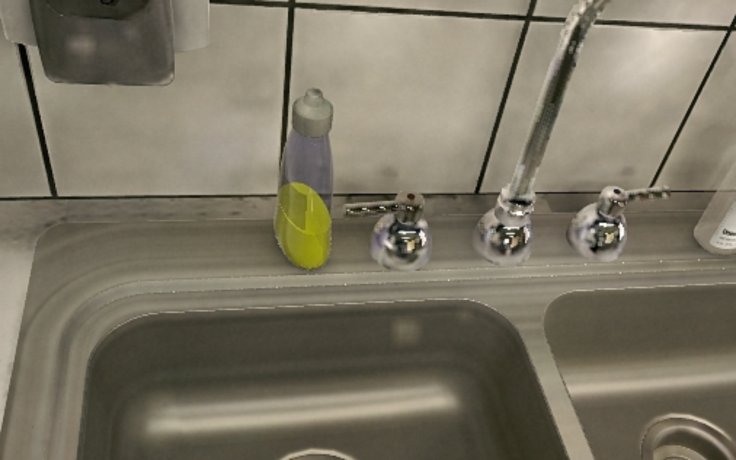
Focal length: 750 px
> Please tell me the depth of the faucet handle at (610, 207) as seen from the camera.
About 702 mm.
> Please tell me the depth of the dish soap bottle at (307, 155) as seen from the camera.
About 596 mm.
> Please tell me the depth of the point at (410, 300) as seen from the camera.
About 671 mm.
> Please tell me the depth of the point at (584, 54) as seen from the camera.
About 681 mm.
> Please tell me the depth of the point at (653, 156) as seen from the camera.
About 787 mm.
